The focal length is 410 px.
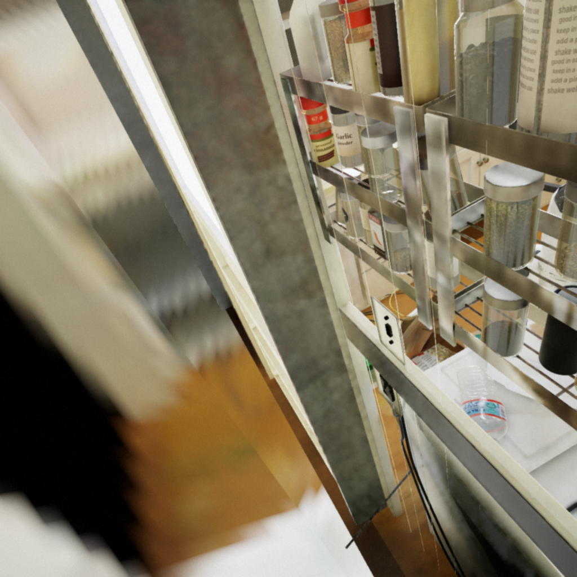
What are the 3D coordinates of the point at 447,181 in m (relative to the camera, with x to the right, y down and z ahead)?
(0.145, -0.098, 0.374)

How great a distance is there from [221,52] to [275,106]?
0.11 meters

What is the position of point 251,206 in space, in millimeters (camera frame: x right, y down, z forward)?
(-68, -149, 749)

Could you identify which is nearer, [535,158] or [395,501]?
[535,158]

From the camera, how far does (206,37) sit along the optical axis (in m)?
0.59

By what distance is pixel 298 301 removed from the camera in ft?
3.00

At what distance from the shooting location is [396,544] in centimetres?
156.6

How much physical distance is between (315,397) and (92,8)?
126.0 cm

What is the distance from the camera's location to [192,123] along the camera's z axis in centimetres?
63.7

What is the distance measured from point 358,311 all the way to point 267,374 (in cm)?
159.2

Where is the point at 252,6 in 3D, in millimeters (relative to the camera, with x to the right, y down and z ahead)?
(-49, -377, 550)

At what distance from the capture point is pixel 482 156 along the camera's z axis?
2295mm

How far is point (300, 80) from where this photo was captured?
548 mm

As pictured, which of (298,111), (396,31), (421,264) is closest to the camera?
(396,31)

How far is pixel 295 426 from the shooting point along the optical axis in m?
2.07

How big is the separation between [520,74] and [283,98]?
40.3 cm

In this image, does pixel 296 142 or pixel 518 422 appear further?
pixel 518 422

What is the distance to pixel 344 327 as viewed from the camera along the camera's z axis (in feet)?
3.08

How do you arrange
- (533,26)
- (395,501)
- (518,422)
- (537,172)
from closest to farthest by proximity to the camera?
(533,26) → (537,172) → (518,422) → (395,501)

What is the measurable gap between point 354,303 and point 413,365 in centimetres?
175.3

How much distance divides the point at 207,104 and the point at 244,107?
0.06 meters

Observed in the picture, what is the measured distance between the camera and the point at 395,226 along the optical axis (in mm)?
549

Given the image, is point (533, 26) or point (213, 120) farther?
point (213, 120)
